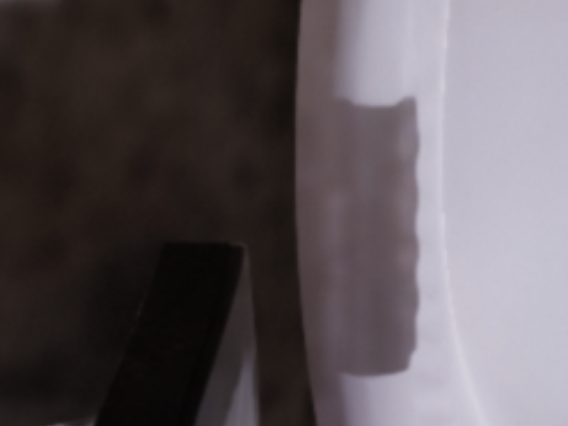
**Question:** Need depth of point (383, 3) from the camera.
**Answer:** 11.4 cm

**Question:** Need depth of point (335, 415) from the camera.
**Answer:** 12.8 cm

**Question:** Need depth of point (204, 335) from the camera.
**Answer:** 11.1 cm

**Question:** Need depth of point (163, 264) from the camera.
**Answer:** 12.2 cm

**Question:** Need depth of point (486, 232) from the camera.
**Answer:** 17.1 cm

